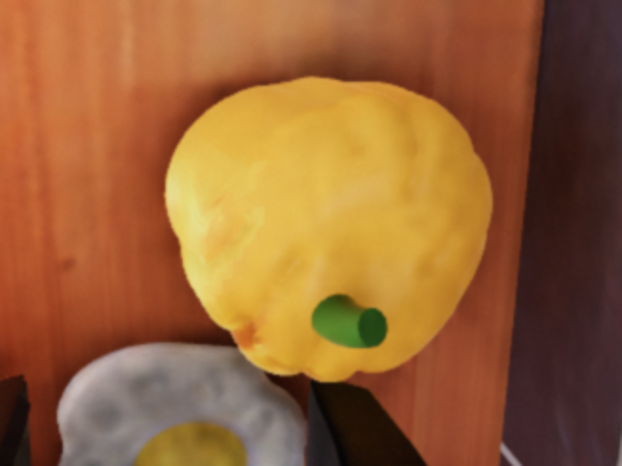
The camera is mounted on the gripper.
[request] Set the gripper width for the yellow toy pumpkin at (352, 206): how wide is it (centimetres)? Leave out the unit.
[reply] 5.2
